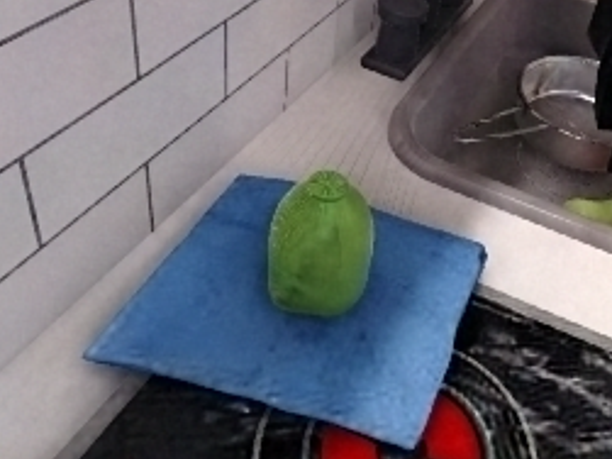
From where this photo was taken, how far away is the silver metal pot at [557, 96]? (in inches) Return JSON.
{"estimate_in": 19.3}

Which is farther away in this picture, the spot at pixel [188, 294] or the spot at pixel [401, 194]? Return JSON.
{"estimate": "spot at pixel [401, 194]"}

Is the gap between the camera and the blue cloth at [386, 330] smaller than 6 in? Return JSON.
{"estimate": false}

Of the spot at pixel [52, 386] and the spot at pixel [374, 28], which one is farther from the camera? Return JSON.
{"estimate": "spot at pixel [374, 28]"}

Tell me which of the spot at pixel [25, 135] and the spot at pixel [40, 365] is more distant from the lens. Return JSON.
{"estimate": "spot at pixel [40, 365]"}

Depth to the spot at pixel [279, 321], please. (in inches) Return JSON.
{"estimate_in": 10.7}

